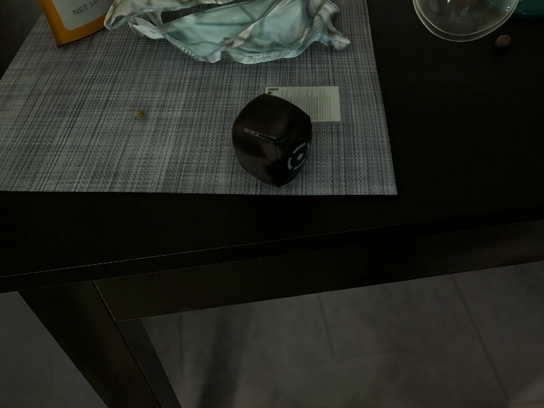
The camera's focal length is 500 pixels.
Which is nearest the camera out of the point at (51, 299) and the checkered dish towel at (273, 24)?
the point at (51, 299)
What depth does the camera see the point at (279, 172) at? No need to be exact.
roughly 33cm
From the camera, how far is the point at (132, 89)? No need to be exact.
roughly 43cm
